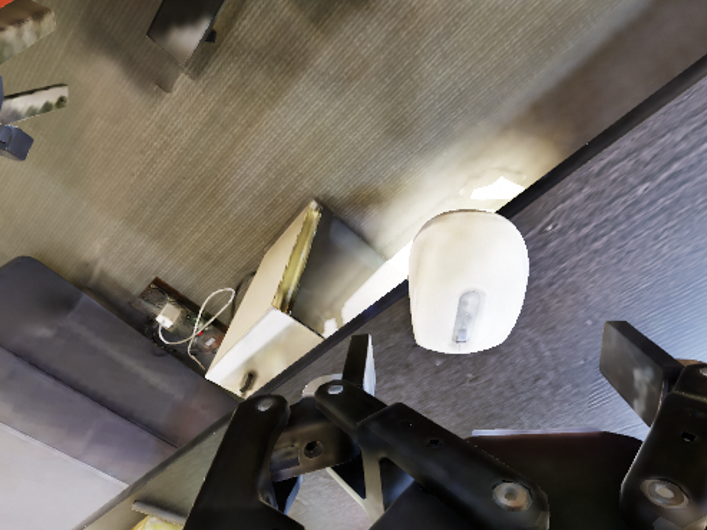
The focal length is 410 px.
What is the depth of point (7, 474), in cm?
89.9
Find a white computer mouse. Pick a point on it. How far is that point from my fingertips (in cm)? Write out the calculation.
Where the fingertips would meet: pixel (479, 336), depth ~ 16.9 cm
White computer mouse: pixel (463, 254), depth ~ 19.4 cm
Forward = object depth - fingertip depth = 19.4 - 16.9 = 2.5 cm
Right of the fingertips ~ -0.1 cm
Down from the fingertips ~ -3.7 cm
Straight-line distance = sqrt(forward**2 + right**2 + down**2) = sqrt(2.5**2 + (-0.1)**2 + (-3.7)**2) = 4.5 cm
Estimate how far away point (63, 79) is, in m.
0.823
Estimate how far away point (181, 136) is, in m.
0.885
